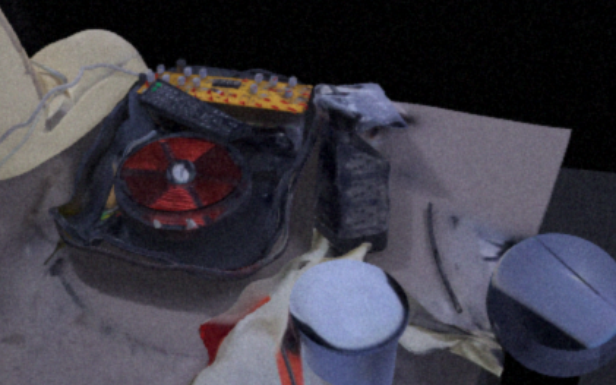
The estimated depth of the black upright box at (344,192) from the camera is 1.25 m.
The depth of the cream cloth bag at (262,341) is 1.08 m.
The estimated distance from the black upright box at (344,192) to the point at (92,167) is 0.39 m.
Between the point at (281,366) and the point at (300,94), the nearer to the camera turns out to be the point at (281,366).
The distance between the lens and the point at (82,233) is 1.24 m.
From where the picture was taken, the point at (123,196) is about 1.23 m away.
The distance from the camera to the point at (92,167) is 1.31 m.
